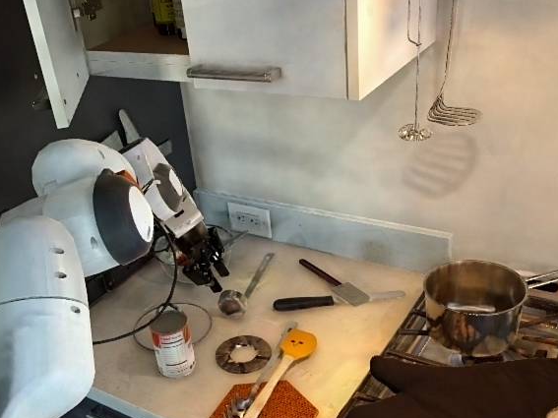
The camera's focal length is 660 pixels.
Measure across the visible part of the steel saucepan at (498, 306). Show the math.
Real span: about 16.8 cm
Edges: (497, 354), (500, 264)
Span in pixels = sqrt((500 - 497)^2 + (354 - 264)^2) = 90 px
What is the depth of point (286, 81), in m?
1.07
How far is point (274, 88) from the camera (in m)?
1.09
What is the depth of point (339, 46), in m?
0.98
